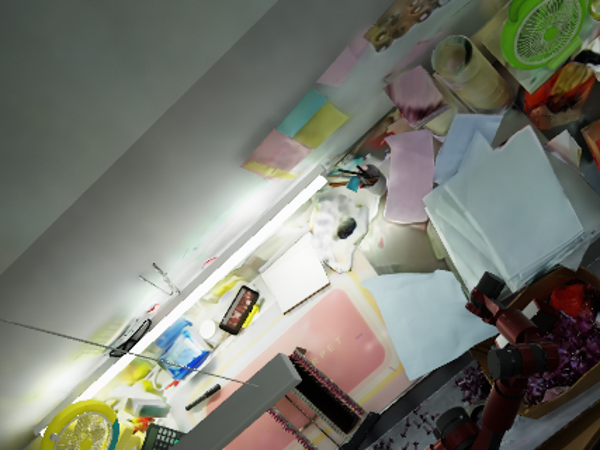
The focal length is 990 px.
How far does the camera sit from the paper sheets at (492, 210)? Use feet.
8.7 feet or so.

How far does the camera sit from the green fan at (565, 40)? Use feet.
8.4 feet or so.

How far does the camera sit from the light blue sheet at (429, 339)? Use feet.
8.9 feet or so.

